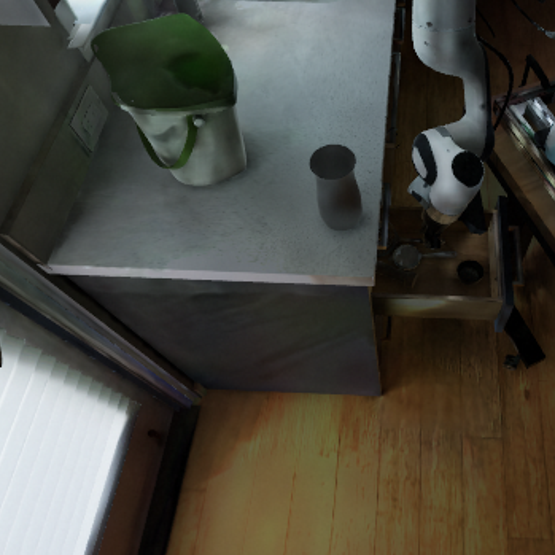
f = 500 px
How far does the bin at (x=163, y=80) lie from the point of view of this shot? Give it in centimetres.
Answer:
around 94.5 cm
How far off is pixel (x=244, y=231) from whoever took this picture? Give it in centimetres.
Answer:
around 103.9 cm
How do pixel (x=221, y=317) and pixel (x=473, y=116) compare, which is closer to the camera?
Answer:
pixel (x=473, y=116)
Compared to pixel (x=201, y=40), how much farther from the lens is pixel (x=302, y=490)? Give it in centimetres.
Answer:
around 63.4 cm
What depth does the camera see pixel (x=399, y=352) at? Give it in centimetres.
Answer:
around 177.6 cm
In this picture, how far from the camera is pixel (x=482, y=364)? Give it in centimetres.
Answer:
around 167.9 cm
